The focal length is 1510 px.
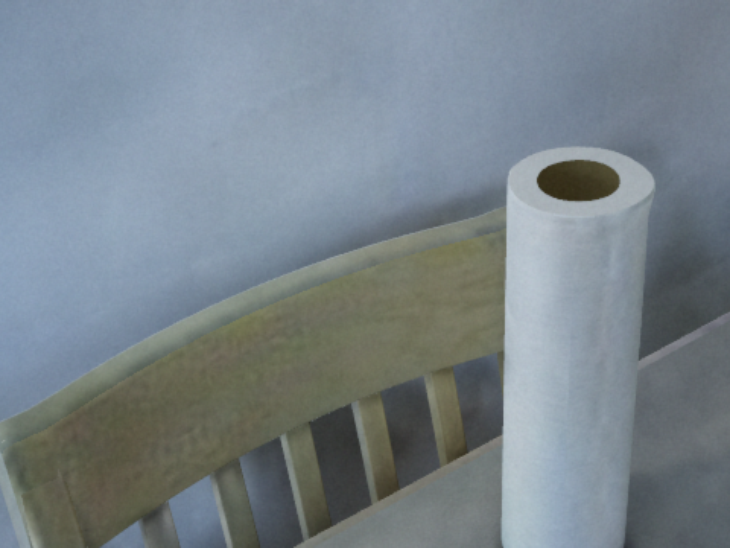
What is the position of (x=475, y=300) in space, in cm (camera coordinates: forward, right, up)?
(111.2, 8.1, -2.0)

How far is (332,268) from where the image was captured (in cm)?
106.3

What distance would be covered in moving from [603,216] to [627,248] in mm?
31

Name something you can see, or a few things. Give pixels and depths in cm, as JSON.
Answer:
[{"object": "white paper towel roll", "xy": [581, 489], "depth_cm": 94.8}, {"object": "wooden chair", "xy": [276, 338], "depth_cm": 104.3}]

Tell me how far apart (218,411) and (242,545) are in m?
0.106

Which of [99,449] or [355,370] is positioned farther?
[355,370]

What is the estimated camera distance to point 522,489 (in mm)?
966

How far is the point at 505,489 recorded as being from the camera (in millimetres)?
988

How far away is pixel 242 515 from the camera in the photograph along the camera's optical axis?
1060 millimetres

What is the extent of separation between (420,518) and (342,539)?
5.7cm

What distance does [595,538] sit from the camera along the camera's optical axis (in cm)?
97.5

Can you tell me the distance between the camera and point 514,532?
0.992 metres

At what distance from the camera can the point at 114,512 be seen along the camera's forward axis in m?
0.981

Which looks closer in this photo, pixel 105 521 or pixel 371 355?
pixel 105 521

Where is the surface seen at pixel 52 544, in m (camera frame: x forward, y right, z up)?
(0.952, -0.195, -0.169)

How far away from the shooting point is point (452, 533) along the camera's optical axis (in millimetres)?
1037

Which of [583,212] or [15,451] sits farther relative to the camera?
[15,451]

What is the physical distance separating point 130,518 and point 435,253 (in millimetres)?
285
